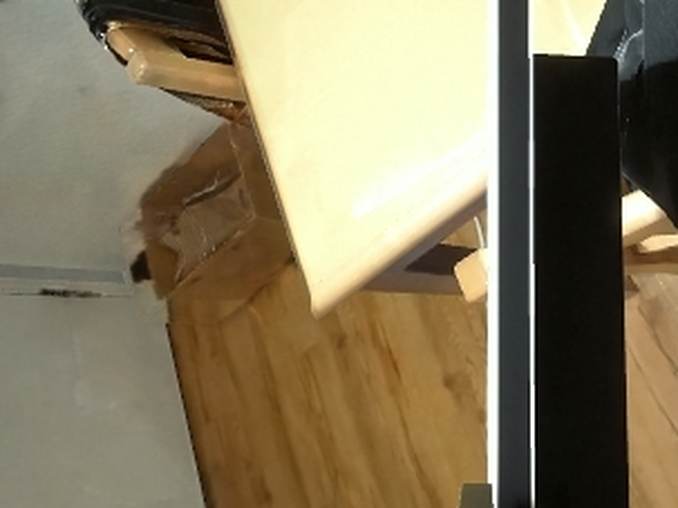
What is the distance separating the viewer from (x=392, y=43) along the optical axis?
72.3 cm

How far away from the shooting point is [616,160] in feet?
0.467

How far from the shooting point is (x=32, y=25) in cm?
151.8

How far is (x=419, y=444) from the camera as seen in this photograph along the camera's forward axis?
1.643 metres

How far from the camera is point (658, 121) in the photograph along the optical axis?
12.39 inches

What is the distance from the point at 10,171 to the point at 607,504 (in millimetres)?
1951

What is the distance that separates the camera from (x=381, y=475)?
5.652 feet

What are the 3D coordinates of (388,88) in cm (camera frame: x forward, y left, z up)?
(72.2, -5.7, 17.4)

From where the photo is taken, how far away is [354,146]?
0.751 m

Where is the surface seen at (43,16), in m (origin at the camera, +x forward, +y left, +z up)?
(1.504, 0.549, 0.470)

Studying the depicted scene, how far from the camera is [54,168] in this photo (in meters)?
1.929

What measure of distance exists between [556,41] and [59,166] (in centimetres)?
159.7

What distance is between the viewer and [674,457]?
119.1cm

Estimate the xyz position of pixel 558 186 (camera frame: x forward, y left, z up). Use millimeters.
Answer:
(143, -48, 15)
